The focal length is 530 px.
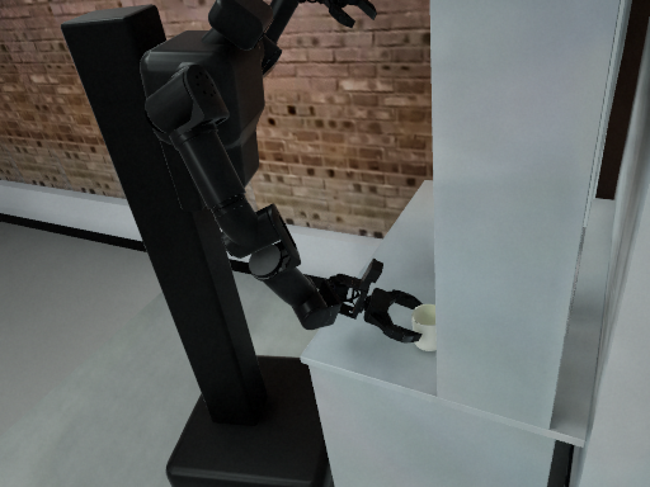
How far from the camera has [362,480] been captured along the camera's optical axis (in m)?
1.604

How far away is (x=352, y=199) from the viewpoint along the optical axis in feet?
8.221

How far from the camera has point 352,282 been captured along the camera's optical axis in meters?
1.303

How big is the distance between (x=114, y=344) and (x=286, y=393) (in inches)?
45.65

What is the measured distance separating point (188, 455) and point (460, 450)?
39.07 inches

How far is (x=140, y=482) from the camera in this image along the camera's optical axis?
2013mm

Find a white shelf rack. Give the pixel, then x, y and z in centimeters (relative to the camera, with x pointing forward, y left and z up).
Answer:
[514, 89], at (76.7, -27.6, 22.4)

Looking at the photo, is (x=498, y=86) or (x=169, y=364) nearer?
(x=498, y=86)

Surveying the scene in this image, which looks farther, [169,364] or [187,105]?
[169,364]

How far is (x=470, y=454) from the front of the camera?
4.238 feet

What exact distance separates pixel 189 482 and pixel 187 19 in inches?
74.84

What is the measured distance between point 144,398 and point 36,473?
0.483 meters

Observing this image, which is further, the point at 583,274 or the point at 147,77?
the point at 583,274

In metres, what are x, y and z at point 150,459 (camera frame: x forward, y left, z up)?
(2.092, 0.692, -0.859)

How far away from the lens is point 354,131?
7.502 feet

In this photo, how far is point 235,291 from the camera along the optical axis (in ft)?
5.592

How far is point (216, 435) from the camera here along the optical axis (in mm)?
1888

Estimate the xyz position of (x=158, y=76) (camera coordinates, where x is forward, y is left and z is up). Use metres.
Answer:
(1.140, 0.361, 0.361)
